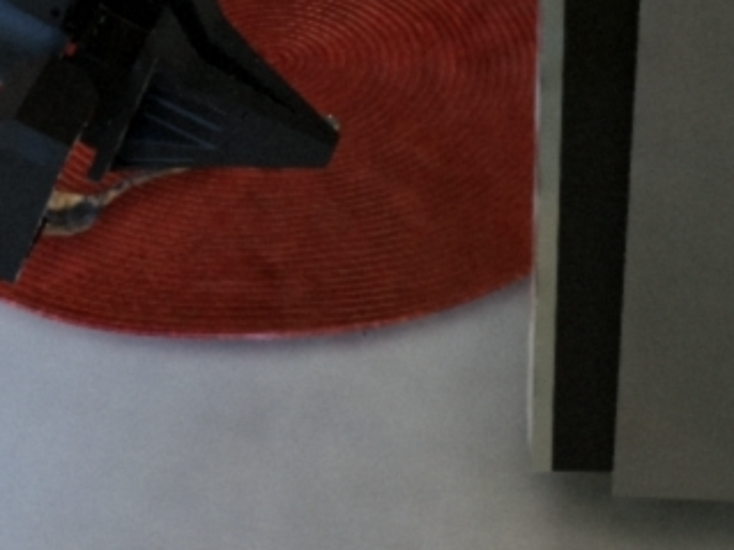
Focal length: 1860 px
Operator: Is the distance from the camera to pixel x=419, y=371 smaller than the distance from the camera to pixel x=684, y=456? Write 1 for yes and 0 for no.
Robot: 0
Operator: Which is nearer in depth, pixel x=592, y=261 or pixel x=249, y=14?
Robot: pixel x=592, y=261
Operator: Depth comparison between pixel x=426, y=194 and pixel x=622, y=90: which is farther?
Robot: pixel x=426, y=194
